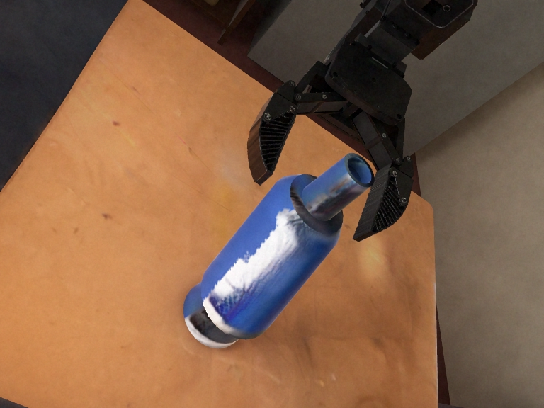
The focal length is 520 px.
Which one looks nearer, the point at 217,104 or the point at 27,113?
the point at 27,113

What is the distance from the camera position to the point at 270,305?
43.5 centimetres

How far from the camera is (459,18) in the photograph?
0.422 meters

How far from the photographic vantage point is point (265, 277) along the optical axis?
0.410m

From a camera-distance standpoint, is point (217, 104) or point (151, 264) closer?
point (151, 264)

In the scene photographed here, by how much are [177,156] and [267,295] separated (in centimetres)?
23.7

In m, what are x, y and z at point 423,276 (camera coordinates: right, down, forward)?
(0.220, 0.105, 0.759)

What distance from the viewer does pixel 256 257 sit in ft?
1.330

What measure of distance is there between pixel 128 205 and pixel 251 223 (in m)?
0.171

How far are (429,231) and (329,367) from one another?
33.8 centimetres

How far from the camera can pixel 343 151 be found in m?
0.792

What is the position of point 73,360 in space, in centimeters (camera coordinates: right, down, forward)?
(-16.1, 12.6, 42.4)

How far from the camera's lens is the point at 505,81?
2112 mm

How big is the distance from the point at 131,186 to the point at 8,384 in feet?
0.718

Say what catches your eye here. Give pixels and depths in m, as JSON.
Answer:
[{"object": "large blue cylinder", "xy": [278, 245], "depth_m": 0.389}]

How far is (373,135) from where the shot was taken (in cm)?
47.5

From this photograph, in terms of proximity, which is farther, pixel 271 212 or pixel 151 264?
pixel 151 264

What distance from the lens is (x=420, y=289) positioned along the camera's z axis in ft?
2.426
